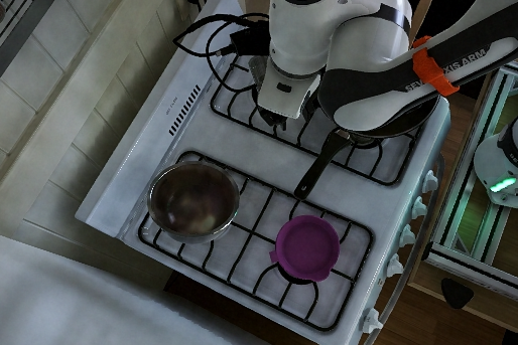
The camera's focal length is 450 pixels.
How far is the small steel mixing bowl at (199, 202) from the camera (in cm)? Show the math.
True size ≈ 17.3 cm
Edge pixels: (163, 170), (224, 230)
Size in the image = √((224 - 163)² + (230 - 170)²) = 86 px
Depth = focal length · true size / size in the image = 450 · 17.3 / 86 = 90.5 cm
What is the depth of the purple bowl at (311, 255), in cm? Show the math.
True size ≈ 12.7 cm
Edge pixels: (278, 232), (336, 261)
Size in the image = √((336 - 278)² + (261 - 232)²) = 65 px
Depth = focal length · true size / size in the image = 450 · 12.7 / 65 = 87.9 cm
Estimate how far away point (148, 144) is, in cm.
94.6
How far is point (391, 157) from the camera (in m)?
1.00
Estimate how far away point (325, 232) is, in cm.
90.5
